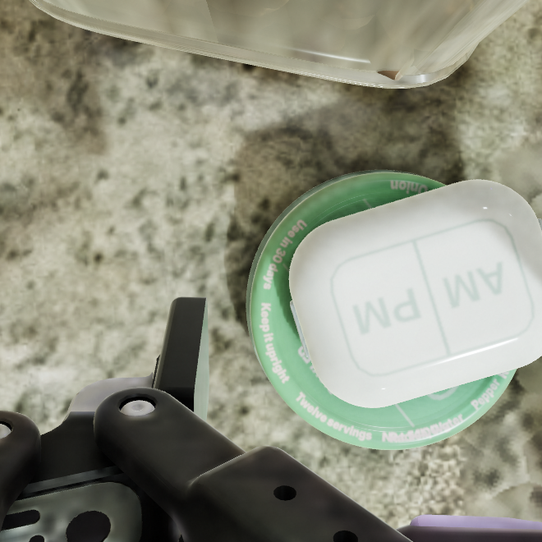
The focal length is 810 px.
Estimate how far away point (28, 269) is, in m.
0.223
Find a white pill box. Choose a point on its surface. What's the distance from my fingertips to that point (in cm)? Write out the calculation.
Where the fingertips would meet: at (418, 319), depth ≈ 16.8 cm
White pill box: at (476, 309), depth ≈ 18.0 cm
Ahead = object depth - fingertip depth = 18.0 - 16.8 = 1.2 cm
Right of the fingertips ≈ 1.6 cm
Down from the fingertips ≈ 0.0 cm
Distance = sqrt(ahead^2 + right^2 + down^2) = sqrt(1.2^2 + 1.6^2 + 0.0^2) = 2.0 cm
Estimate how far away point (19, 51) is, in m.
0.225
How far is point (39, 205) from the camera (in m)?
0.223
